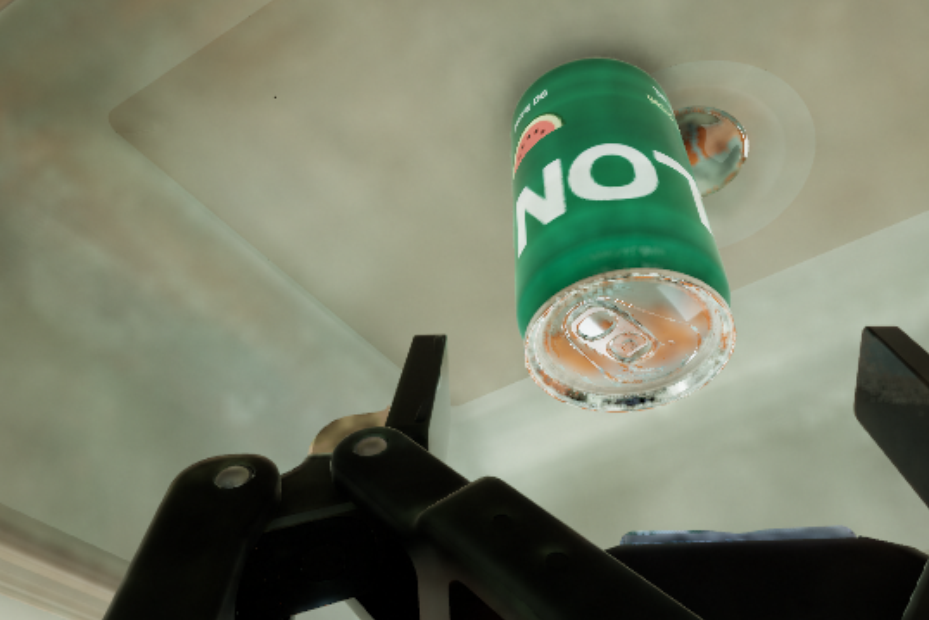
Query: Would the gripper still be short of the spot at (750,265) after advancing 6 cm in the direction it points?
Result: yes
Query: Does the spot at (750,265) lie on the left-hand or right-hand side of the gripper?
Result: right
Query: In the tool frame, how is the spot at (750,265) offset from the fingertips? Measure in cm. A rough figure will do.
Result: right 7; down 4; forward 15
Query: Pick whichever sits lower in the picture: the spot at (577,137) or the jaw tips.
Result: the jaw tips
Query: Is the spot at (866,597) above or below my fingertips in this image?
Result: below
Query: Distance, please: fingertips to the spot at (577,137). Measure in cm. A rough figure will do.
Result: 7
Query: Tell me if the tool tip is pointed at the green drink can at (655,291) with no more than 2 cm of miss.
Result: yes
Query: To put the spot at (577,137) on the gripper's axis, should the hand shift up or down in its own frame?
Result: up
